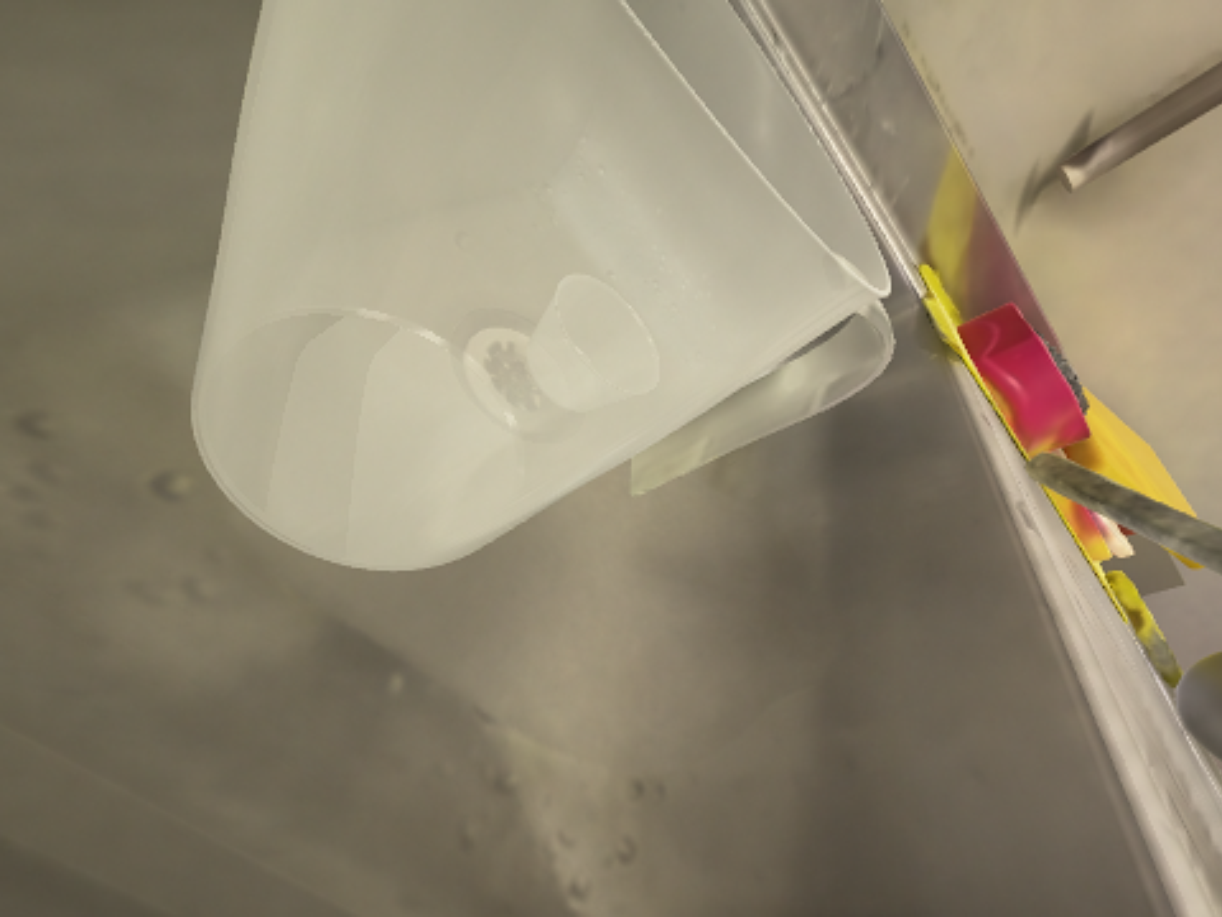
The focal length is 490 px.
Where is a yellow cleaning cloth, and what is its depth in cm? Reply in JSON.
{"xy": [948, 334], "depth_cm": 29.6}
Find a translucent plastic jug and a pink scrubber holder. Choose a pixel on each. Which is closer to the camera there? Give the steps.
Translucent plastic jug: pixel (482, 174), depth ≈ 6.0 cm
Pink scrubber holder: pixel (991, 337), depth ≈ 33.6 cm
Compare the depths: 6.0 < 33.6
Closer: translucent plastic jug
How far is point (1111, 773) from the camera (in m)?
0.112
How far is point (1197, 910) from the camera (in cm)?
9.2
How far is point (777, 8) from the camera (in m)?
0.331
